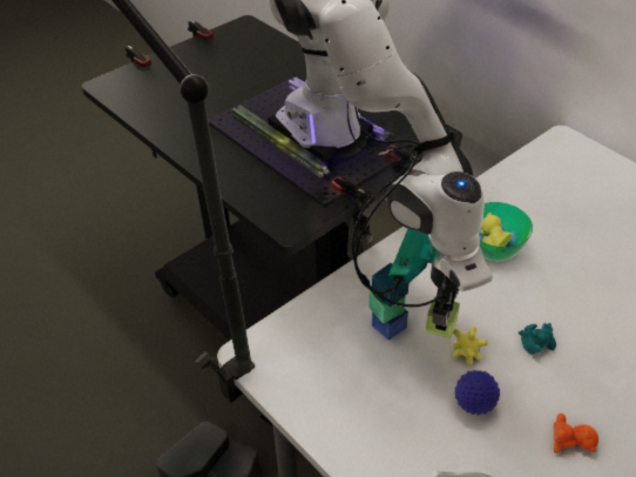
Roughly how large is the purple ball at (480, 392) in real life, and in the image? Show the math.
Actual span ~ 8.4 cm
Opposite edges: (454, 392), (499, 392)
Span in the image = 499 - 454 = 45 px
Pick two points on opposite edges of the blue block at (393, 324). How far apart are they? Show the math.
Actual span ~ 7.4 cm
Opposite edges: (372, 326), (407, 324)
Span in the image = sqrt((407 - 372)**2 + (326 - 324)**2) = 35 px
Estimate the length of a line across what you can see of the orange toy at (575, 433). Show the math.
Actual span ~ 8.1 cm
Opposite edges: (553, 433), (597, 433)
Span in the image = 597 - 553 = 44 px
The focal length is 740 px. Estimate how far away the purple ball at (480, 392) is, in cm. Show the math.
Distance from the camera = focal length * actual span / span in the image = 740 * 8.4 / 45 = 138.1 cm
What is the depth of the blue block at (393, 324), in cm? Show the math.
Distance from the camera = focal length * actual span / span in the image = 740 * 7.4 / 35 = 156.5 cm
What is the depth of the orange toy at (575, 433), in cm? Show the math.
Distance from the camera = focal length * actual span / span in the image = 740 * 8.1 / 44 = 136.2 cm
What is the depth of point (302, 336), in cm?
156.2
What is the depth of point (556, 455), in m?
1.369
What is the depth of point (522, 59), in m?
2.104
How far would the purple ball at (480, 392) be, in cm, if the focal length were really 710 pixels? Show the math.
Distance from the camera = focal length * actual span / span in the image = 710 * 8.4 / 45 = 132.5 cm
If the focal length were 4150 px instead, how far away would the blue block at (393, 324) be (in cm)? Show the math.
Distance from the camera = focal length * actual span / span in the image = 4150 * 7.4 / 35 = 877.4 cm
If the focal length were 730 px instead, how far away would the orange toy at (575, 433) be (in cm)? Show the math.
Distance from the camera = focal length * actual span / span in the image = 730 * 8.1 / 44 = 134.4 cm
